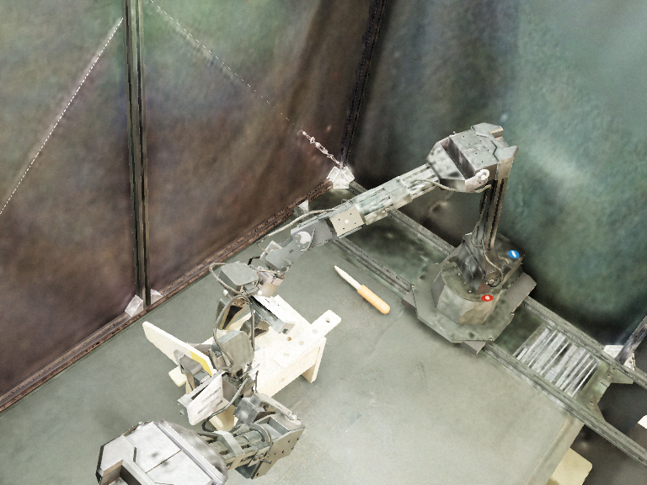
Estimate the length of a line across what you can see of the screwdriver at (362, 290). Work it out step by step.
Physical size: about 15.4 cm
Edge pixels: (334, 266), (388, 311)
Size in the image = sqrt((388 - 334)^2 + (311 - 266)^2) = 70 px
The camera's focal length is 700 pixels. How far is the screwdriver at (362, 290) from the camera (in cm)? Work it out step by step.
Depth = focal length * physical size / size in the image = 700 * 15.4 / 70 = 154.0 cm
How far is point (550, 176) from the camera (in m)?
1.407
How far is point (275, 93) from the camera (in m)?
1.306
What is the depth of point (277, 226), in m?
1.570
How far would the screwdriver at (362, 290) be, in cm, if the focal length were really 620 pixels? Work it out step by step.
Depth = focal length * physical size / size in the image = 620 * 15.4 / 70 = 136.4 cm
